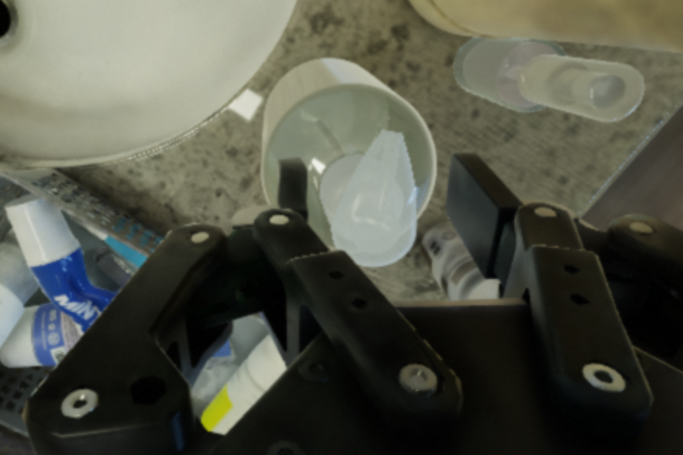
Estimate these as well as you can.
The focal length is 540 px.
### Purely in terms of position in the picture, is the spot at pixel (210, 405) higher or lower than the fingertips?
lower

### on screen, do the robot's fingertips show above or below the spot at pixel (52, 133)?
below

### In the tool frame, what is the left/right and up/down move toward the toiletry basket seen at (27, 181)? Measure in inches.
6 left and 2 down

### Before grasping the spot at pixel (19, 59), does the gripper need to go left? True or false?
true

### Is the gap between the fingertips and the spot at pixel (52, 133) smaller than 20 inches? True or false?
true

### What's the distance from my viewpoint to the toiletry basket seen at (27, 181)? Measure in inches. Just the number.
11

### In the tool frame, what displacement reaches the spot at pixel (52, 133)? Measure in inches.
8 left, 3 down and 9 forward

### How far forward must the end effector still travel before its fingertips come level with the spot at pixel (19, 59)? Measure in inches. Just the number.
12

